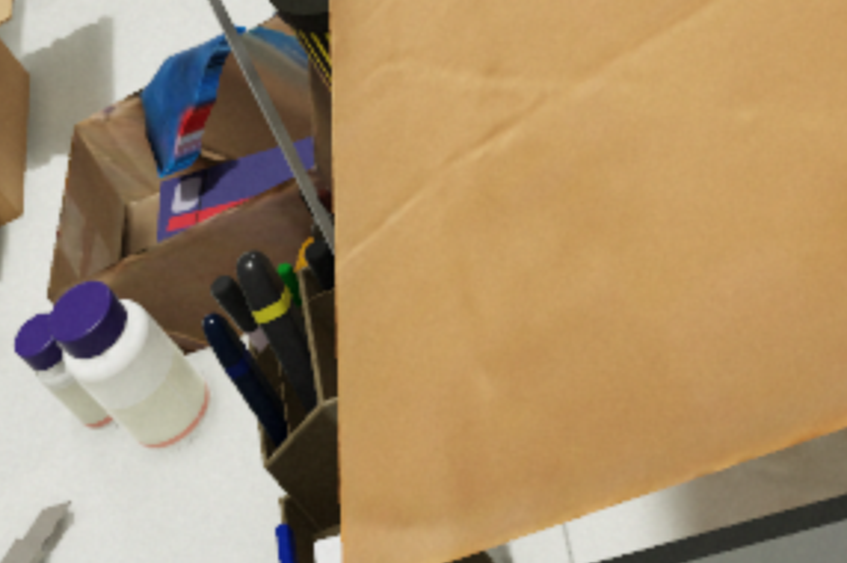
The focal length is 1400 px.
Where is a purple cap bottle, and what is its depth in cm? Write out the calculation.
Position in the image: (131, 389)
Endpoints: (109, 413), (177, 349)
Size in the image = √((177 - 109)² + (413 - 349)²) = 93 px
Physical size ≈ 5.6 cm
Depth = focal length · physical size / size in the image = 1400 · 5.6 / 93 = 84.3 cm
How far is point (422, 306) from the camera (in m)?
0.41
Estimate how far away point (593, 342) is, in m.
0.35
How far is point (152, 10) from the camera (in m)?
1.21
